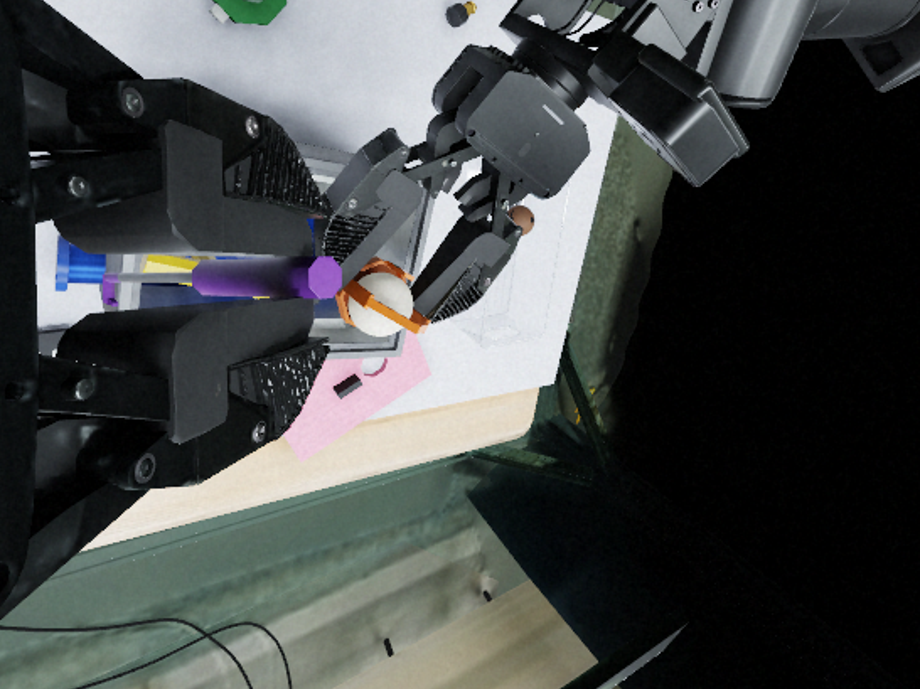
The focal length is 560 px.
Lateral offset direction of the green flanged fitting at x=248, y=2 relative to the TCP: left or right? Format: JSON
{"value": "left"}
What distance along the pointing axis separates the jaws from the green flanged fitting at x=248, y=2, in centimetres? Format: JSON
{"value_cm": 22.7}
